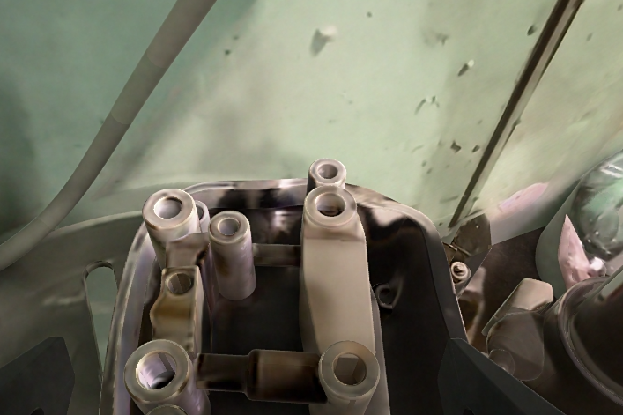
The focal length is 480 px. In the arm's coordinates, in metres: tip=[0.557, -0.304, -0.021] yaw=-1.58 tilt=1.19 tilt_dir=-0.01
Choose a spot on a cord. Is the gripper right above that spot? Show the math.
Cord: at (151, 64)
Where the gripper would land: (259, 377)
Error right in the image ≈ -0.038 m
Error up in the image ≈ 0.099 m
Image right, in the arm's axes = (cos(yaw), sin(yaw)) = (cos(-1.58), sin(-1.58)) = (-0.009, -1.000)
Image up, in the arm's axes = (-sin(yaw), cos(yaw)) = (1.000, -0.009)
Move = error right × image right + error up × image up = -0.038 × (-0.009, -1.000) + 0.099 × (1.000, -0.009) = (0.099, 0.037) m
Goal = tip + move = (0.557, -0.304) + (0.099, 0.037) = (0.656, -0.267) m
Length of the move = √(0.099² + 0.037²) = 0.106 m
Lined up (within 0.02 m)? 0.106 ≥ 0.02, so no
